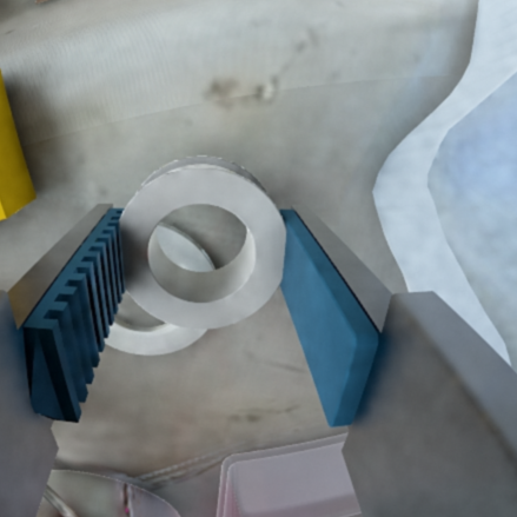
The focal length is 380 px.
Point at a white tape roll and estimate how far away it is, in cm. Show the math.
Position in the image: (238, 285)
Edge pixels: (196, 156), (211, 328)
Apparent size = sqrt((211 - 196)**2 + (328 - 156)**2) = 173 px
Real size ~ 3.9 cm
Distance = focal length * real size / apparent size = 380 * 3.9 / 173 = 8.6 cm
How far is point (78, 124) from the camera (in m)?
0.104
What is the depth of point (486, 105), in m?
0.067
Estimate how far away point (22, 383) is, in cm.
3.7
